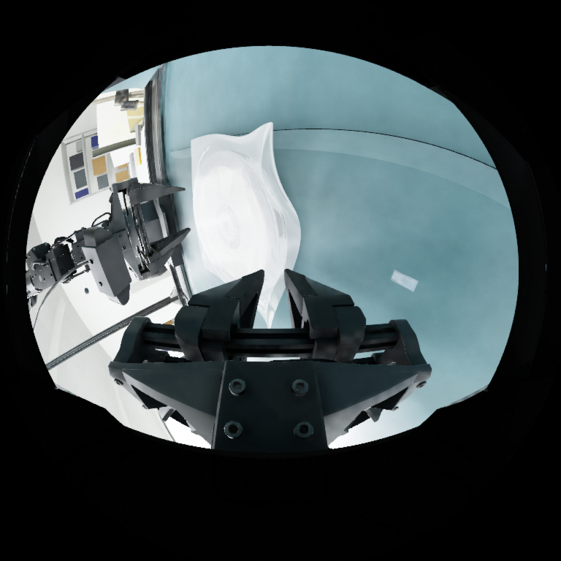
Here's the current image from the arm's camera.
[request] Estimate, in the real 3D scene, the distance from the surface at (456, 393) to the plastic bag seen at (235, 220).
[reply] 27.0 centimetres
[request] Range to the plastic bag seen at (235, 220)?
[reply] 20.3 centimetres
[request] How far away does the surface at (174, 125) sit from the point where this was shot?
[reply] 25.2 centimetres
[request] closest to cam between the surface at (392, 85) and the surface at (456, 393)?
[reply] The surface at (392, 85)
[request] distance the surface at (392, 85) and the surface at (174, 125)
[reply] 36.2 centimetres
